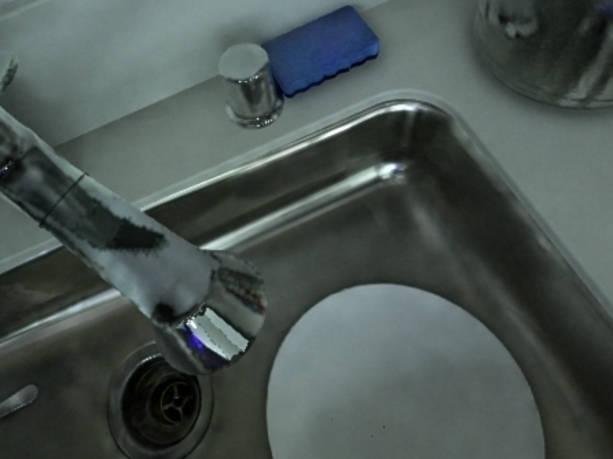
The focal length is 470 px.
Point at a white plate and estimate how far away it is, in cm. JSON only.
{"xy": [375, 434], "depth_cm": 42.6}
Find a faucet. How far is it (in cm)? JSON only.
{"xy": [190, 318], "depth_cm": 19.0}
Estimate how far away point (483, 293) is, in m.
0.46
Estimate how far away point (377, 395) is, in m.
0.44
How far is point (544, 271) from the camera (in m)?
0.38
